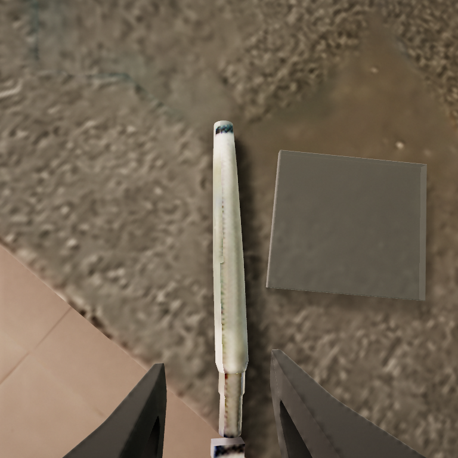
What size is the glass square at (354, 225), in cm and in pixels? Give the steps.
Real size: about 6.8 cm
Opposite edges: (272, 218), (426, 232)
Size in pixels = sqrt((426 - 272)^2 + (232 - 218)^2) = 155 px
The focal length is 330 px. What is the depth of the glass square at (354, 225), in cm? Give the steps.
Depth = focal length * real size / size in pixels = 330 * 6.8 / 155 = 14.5 cm
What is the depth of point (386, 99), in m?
0.159
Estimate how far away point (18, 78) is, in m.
0.153
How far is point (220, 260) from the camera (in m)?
0.133
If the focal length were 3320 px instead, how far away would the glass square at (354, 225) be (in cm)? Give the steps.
Depth = focal length * real size / size in pixels = 3320 * 6.8 / 155 = 145.7 cm
